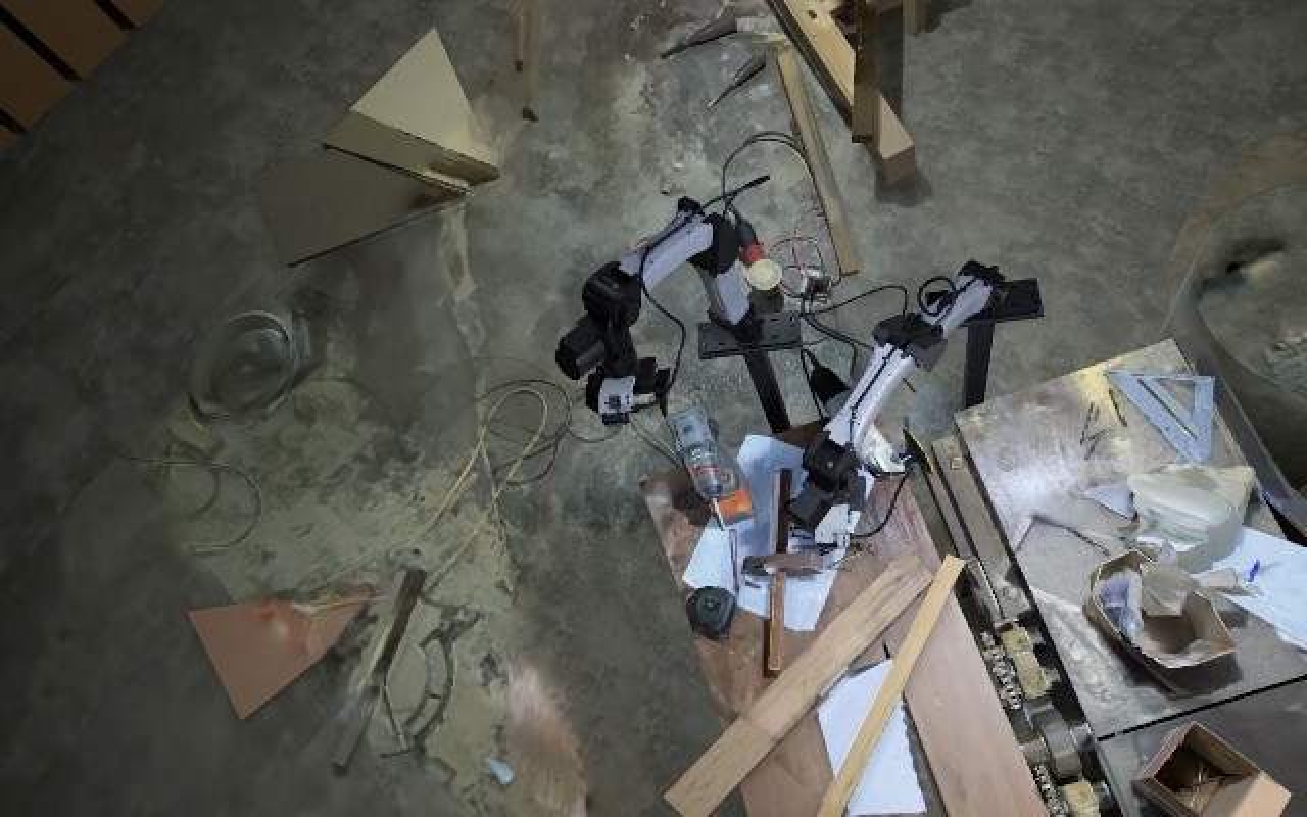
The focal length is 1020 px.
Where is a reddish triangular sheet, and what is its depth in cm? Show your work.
Pixel: (282, 656)
Edge pixels: (214, 666), (358, 594)
Span in the image = √((358 - 214)² + (666 - 594)²) = 161 px
Actual span ≈ 49.9 cm
Depth = focal length × actual span / span in the image = 1020 × 49.9 / 161 = 316.1 cm
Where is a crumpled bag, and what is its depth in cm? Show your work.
Pixel: (1216, 517)
Edge pixels: (1133, 502), (1241, 524)
Span in the image = √((1241 - 1133)² + (524 - 502)²) = 110 px
Actual span ≈ 17.8 cm
Depth = focal length × actual span / span in the image = 1020 × 17.8 / 110 = 165.1 cm
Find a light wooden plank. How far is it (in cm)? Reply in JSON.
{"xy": [875, 717], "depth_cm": 172.2}
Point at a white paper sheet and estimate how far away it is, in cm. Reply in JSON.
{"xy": [895, 773], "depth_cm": 170.0}
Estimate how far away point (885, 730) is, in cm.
172.8
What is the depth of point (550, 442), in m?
3.085
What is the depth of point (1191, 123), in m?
2.930
